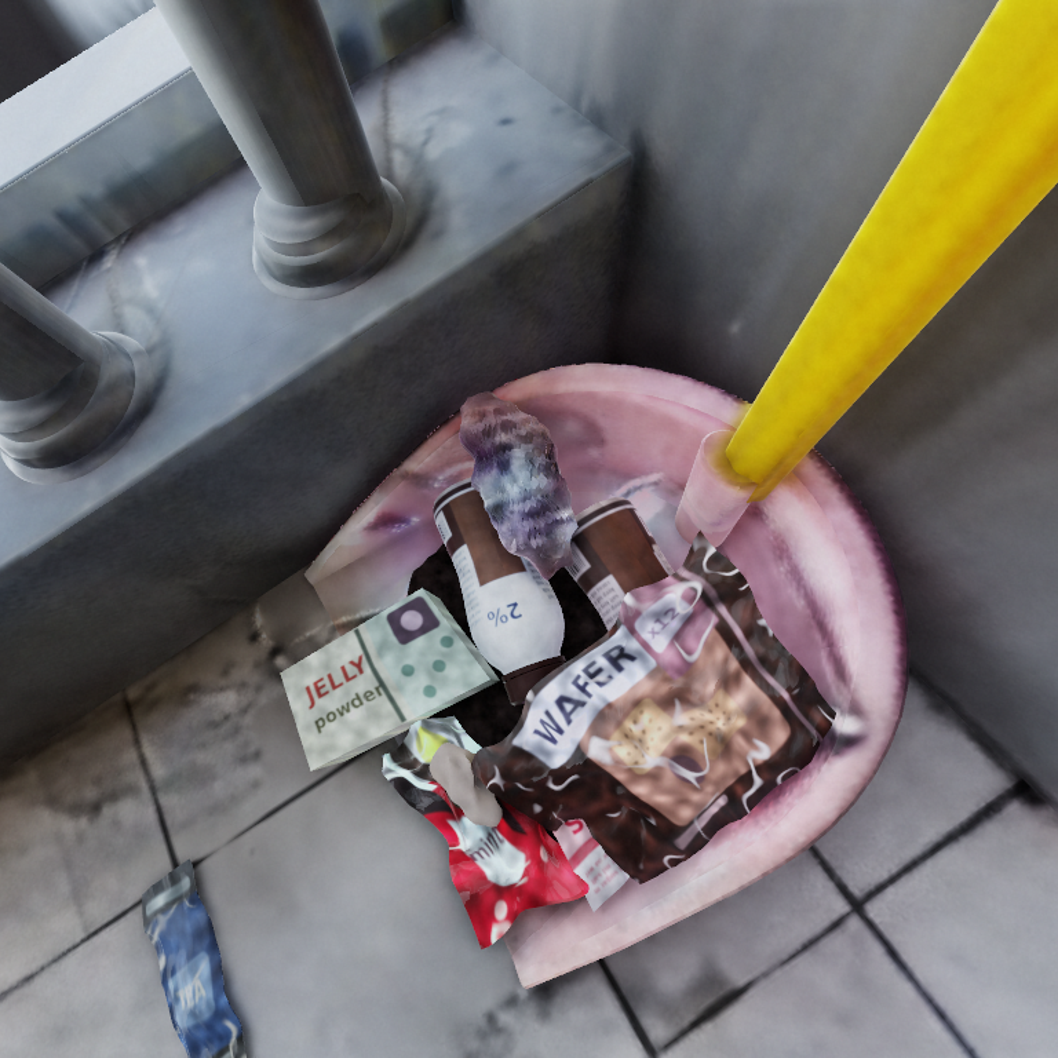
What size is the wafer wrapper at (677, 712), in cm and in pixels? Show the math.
Actual size ≈ 14.9 cm
Edge pixels: (543, 826), (772, 632)
Size in the image = √((772 − 543)² + (826 − 632)²) = 300 px
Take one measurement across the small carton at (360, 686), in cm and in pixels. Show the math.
Actual size ≈ 11.0 cm
Edge pixels: (295, 721), (464, 632)
Size in the image = √((464 − 295)² + (721 − 632)²) = 191 px
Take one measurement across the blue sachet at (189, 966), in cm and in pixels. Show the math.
Actual size ≈ 3.8 cm
Edge pixels: (159, 975), (220, 957)
Size in the image = √((220 − 159)² + (975 − 957)²) = 64 px
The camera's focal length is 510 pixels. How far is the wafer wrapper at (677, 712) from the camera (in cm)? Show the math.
Depth = focal length × actual size ÷ size in the image = 510 × 14.9 ÷ 300 = 25.3 cm
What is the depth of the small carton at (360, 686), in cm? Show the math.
Depth = focal length × actual size ÷ size in the image = 510 × 11.0 ÷ 191 = 29.4 cm
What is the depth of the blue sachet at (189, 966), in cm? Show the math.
Depth = focal length × actual size ÷ size in the image = 510 × 3.8 ÷ 64 = 30.3 cm
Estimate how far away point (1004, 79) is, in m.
0.091
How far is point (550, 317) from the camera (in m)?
0.299
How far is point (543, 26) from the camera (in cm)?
23.5
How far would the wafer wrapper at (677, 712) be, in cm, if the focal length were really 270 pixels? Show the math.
Depth = focal length × actual size ÷ size in the image = 270 × 14.9 ÷ 300 = 13.4 cm
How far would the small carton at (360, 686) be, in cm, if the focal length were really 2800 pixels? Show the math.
Depth = focal length × actual size ÷ size in the image = 2800 × 11.0 ÷ 191 = 161.3 cm
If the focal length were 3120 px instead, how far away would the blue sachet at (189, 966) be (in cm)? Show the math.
Depth = focal length × actual size ÷ size in the image = 3120 × 3.8 ÷ 64 = 185.2 cm
